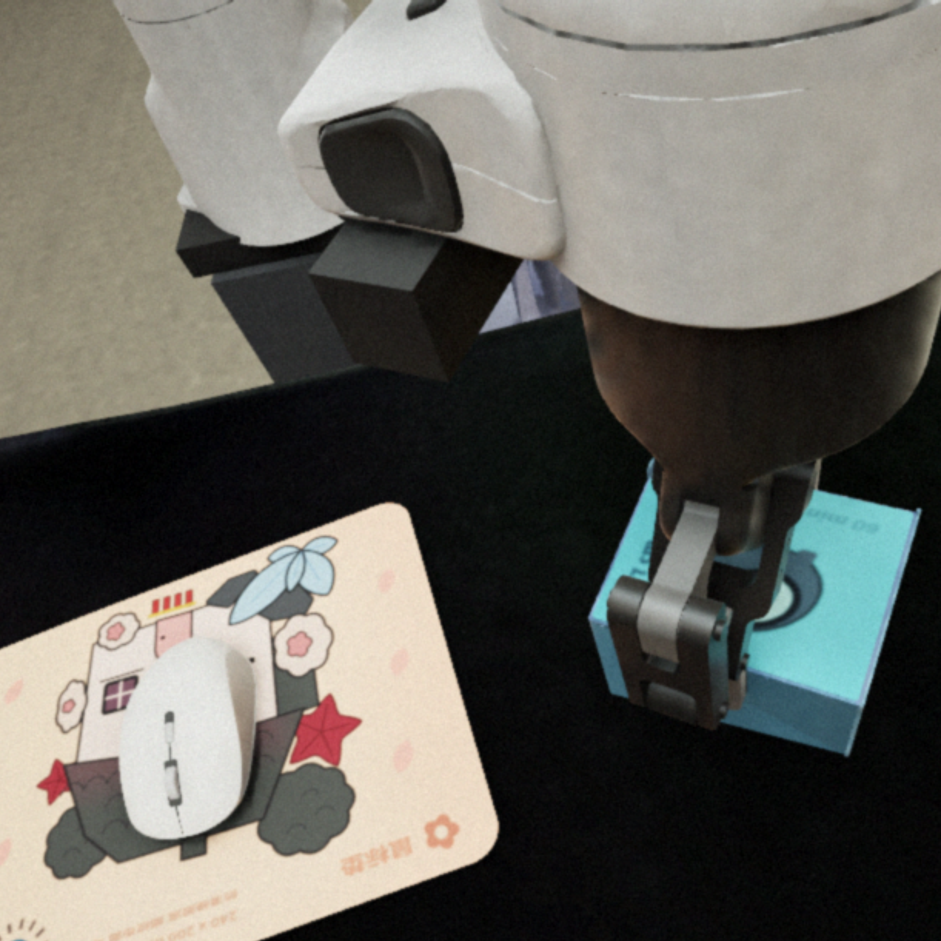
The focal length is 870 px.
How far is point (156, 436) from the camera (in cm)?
55.7
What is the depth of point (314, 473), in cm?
51.2
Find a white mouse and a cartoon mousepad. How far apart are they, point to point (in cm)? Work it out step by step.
White mouse: at (180, 693), depth ≈ 41.3 cm
Cartoon mousepad: at (333, 832), depth ≈ 39.5 cm
Offset across the image ≈ 9.7 cm
Depth offset = 41.3 - 39.5 = 1.8 cm
Straight-line distance = √(offset across the image² + depth offset²) = √(9.7² + 1.8²) = 9.9 cm
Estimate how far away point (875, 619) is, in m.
0.268
